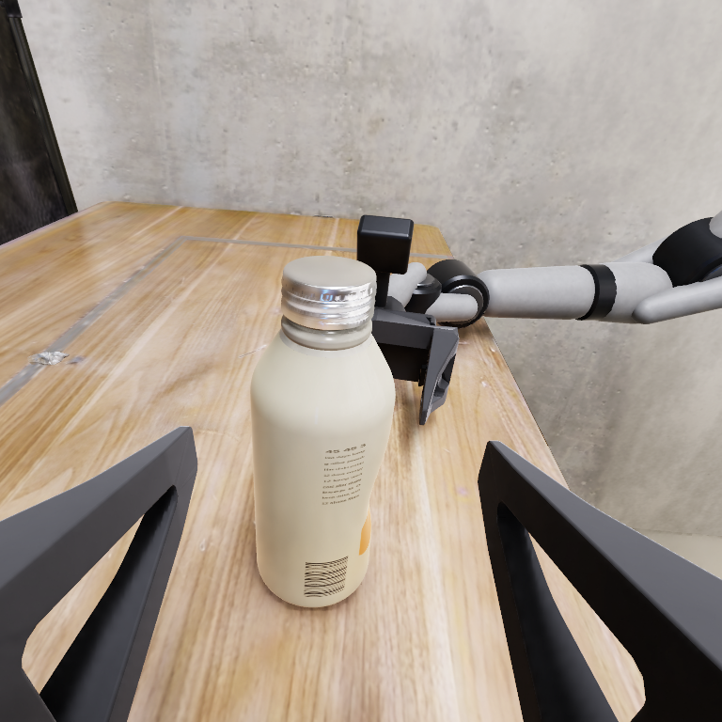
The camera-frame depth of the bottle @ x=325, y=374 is 7 inches.
